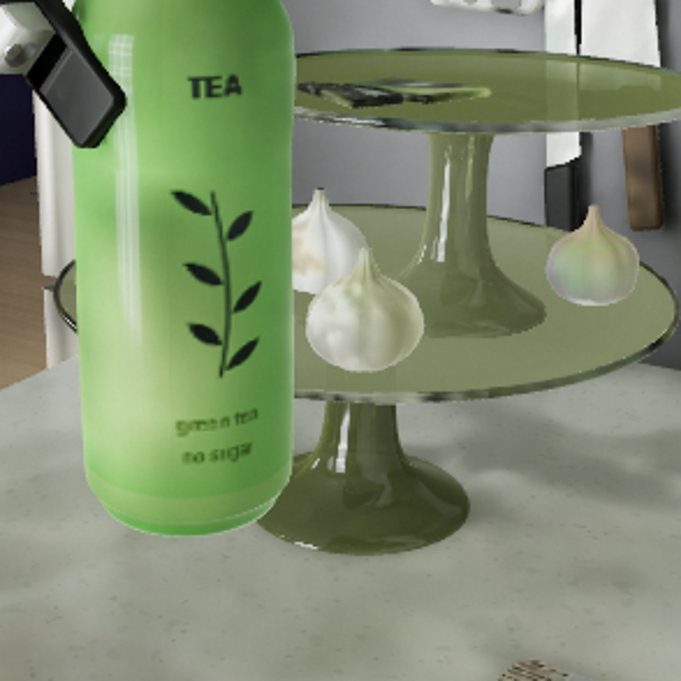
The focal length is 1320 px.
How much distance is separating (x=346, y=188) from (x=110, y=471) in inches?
23.00

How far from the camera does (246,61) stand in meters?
0.351

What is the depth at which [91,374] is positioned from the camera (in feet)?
1.289

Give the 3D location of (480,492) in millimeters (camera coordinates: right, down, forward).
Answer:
(74, 80, 701)

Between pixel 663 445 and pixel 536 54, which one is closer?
pixel 536 54

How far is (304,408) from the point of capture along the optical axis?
80.1 centimetres

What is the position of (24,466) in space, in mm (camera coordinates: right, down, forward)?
(-173, 69, 716)

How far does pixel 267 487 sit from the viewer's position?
0.408 m

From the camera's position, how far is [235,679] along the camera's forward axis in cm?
53.5

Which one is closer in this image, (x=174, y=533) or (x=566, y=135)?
(x=174, y=533)

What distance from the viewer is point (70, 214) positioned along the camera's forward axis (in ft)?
3.657

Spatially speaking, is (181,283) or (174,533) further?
(174,533)

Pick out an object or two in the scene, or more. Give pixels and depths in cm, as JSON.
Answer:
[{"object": "green bottle", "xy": [198, 297], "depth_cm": 37.1}, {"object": "green glass cake stand", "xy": [640, 91], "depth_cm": 62.4}]

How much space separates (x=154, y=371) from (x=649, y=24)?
0.534 m

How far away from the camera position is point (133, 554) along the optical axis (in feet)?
2.062

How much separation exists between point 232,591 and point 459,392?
0.529ft

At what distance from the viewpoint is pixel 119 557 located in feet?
2.054
